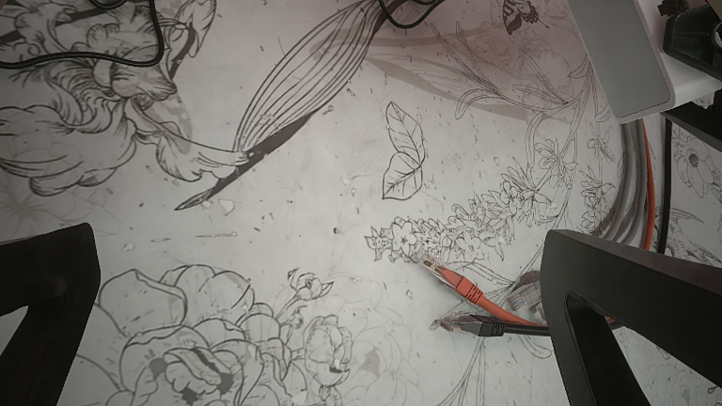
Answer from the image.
> I want to know how far the spot at (604, 364) is from the camera. Reply in plain English.
Roughly 9.8 cm from the viewpoint.
> I want to know how far the red network cable located at (447, 275) is from the camera. Reply in plain English.
Roughly 31.3 cm from the viewpoint.
> I want to know how far the spot at (227, 170) is from the camera. Reply in plain English.
Roughly 26.8 cm from the viewpoint.
